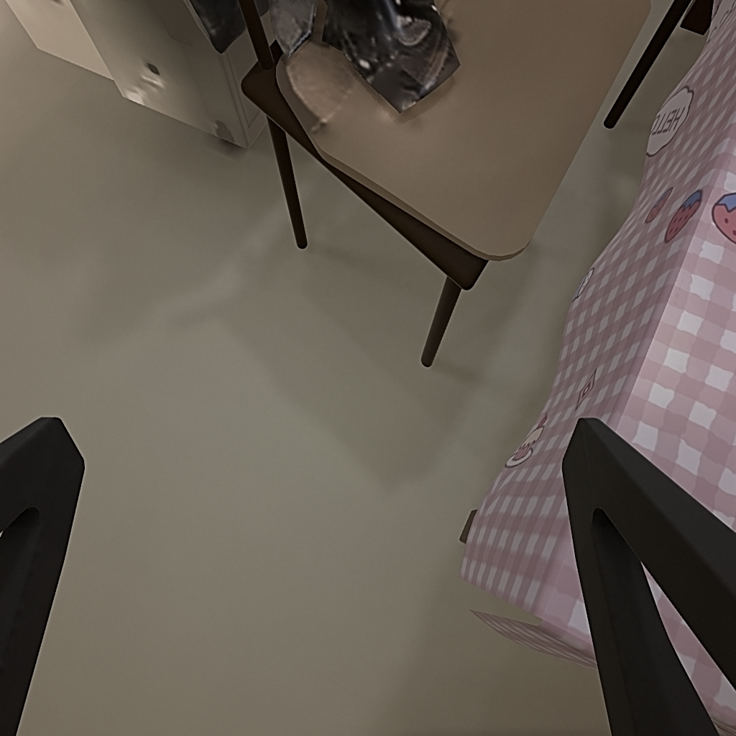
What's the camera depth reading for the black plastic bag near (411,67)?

About 0.662 meters.

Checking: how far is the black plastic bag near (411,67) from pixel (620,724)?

About 0.710 meters apart.

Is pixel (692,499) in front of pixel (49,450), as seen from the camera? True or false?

True.

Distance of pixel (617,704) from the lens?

I'd say 0.084 meters.

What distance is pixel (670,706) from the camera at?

About 0.079 meters.

